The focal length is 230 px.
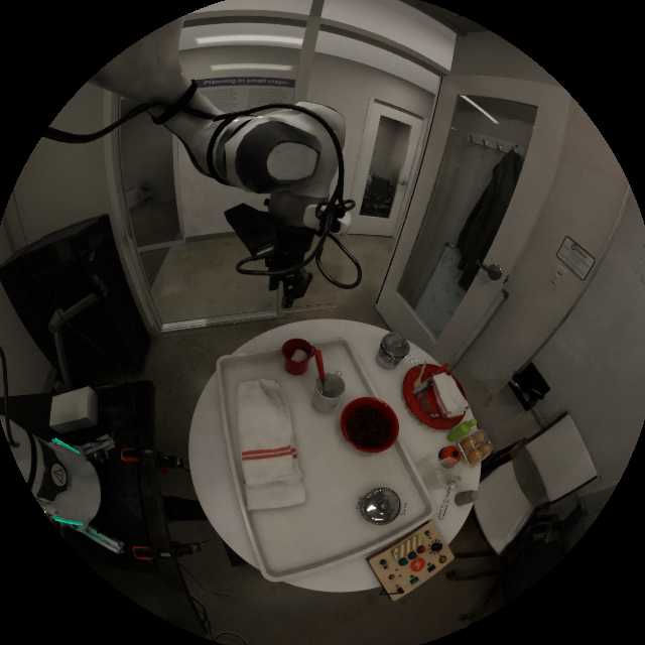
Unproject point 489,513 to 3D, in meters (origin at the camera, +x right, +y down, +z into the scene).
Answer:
(0.780, 0.893, 0.615)

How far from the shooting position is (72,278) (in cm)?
71.8

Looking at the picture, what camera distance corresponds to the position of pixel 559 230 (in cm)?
64.0

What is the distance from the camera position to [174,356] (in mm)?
1478

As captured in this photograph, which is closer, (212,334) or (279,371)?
(279,371)

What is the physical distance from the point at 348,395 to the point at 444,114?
1.75 m

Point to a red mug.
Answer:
[297,344]

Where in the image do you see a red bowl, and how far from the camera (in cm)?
(350,407), 59.2 cm

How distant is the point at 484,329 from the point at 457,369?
40.8 cm

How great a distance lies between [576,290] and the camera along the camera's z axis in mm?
614

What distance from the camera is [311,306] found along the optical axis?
6.862ft

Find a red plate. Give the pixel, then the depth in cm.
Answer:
(414, 406), 65.3 cm

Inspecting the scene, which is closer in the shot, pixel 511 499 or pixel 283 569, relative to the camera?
pixel 283 569

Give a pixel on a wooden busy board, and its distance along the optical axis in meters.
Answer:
(430, 550), 0.323 meters

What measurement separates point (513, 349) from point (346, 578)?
1356 mm

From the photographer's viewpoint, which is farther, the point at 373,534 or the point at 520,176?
the point at 520,176

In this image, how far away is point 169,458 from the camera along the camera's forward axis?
0.36 m

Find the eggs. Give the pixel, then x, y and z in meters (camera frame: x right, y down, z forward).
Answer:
(472, 448), at (0.434, 0.366, 0.505)

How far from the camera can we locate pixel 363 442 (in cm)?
54.4

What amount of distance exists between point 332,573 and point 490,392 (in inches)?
54.99

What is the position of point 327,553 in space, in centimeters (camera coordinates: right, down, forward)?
(1.0, 52.5, 34.0)

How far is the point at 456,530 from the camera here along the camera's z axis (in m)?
0.37

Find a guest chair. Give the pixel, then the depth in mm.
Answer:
(548, 450), 657 mm
